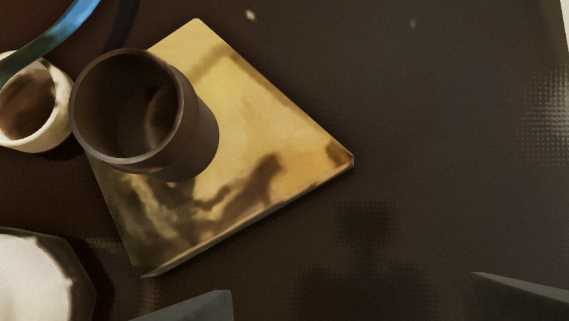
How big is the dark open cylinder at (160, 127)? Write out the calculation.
Real span ≈ 4.4 cm
Edges: (78, 76), (212, 159)
Span in the image = sqrt((212 - 78)^2 + (159 - 76)^2) = 158 px
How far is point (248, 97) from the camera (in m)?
0.162
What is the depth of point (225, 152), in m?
0.160
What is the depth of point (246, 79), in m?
0.162
